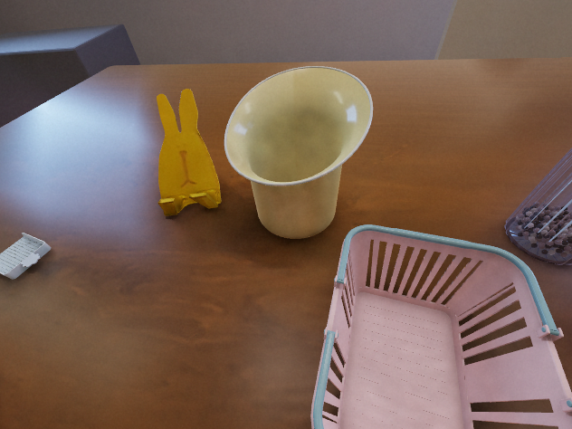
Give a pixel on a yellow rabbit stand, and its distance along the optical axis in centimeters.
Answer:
[178, 186], 36.0 centimeters

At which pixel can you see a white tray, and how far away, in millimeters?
(18, 260), 319 millimeters

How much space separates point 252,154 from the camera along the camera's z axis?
0.307 metres

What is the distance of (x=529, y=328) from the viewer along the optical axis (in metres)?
0.170

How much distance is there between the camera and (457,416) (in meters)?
0.196

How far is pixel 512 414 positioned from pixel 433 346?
68 millimetres

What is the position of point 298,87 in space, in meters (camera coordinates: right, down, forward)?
(0.013, -0.149, 0.297)

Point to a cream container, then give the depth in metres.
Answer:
(290, 139), 0.333 metres

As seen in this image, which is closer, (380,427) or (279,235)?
(380,427)

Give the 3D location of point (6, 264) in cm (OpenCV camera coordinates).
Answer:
(-35.2, 6.1, 31.5)

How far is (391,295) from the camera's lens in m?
0.257

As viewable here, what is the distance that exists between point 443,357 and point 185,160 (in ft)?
1.213

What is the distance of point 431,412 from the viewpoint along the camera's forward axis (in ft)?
0.651

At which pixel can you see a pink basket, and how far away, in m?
(433, 390), 0.208 m

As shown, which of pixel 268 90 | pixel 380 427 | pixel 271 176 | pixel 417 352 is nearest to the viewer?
pixel 380 427

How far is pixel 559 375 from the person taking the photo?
0.145 meters

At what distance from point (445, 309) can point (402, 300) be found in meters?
0.038

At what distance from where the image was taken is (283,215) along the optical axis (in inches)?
11.38

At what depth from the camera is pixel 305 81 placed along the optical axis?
0.295 m

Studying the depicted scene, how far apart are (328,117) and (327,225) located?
12.9 cm

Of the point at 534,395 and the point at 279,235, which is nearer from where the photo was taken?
the point at 534,395
